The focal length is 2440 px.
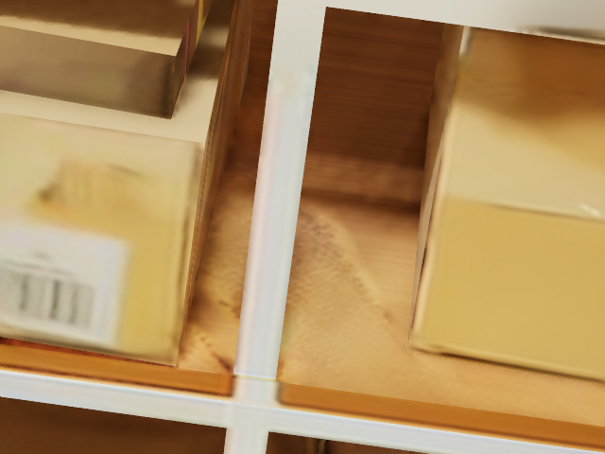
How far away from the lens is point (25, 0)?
1.370m

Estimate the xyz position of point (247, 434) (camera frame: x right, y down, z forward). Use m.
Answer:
(-0.034, 0.126, 1.484)

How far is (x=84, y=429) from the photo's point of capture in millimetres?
1919

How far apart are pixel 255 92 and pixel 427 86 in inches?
4.89

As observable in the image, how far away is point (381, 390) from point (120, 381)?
0.156 meters

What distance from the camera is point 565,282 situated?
144.2 centimetres

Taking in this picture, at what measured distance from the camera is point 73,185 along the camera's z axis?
1.382 m

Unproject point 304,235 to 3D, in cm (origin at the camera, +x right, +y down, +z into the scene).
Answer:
(0.2, 0.5, 156.9)

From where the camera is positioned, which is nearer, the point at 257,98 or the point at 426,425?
the point at 426,425

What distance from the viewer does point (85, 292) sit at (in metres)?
1.428

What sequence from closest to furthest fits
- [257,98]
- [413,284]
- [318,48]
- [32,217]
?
[318,48]
[32,217]
[413,284]
[257,98]

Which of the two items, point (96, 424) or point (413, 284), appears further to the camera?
point (96, 424)

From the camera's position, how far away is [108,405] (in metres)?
1.477

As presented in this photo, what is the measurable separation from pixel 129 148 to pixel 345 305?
218 millimetres

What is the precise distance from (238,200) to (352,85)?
0.164 metres

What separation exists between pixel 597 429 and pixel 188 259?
10.55 inches

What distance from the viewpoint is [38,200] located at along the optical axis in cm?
139.1

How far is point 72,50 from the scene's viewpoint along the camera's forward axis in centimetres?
135.1

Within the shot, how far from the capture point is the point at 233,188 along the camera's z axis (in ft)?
5.246

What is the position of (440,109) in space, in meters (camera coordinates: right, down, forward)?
(0.086, -0.073, 1.525)

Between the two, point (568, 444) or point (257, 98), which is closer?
point (568, 444)

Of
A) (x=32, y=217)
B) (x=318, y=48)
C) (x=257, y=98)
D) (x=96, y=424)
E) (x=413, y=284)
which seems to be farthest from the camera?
(x=96, y=424)

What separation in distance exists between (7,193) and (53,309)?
86 mm
